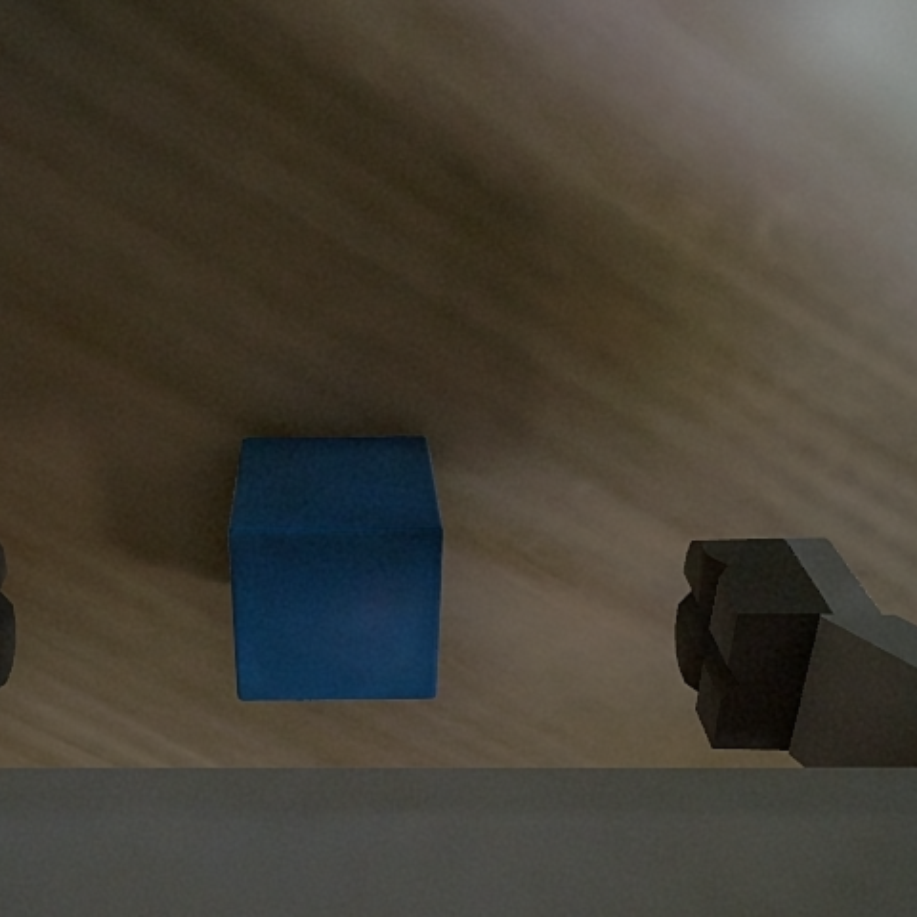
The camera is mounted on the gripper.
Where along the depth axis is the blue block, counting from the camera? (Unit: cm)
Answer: 13.8 cm
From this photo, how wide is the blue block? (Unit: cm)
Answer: 2.5 cm
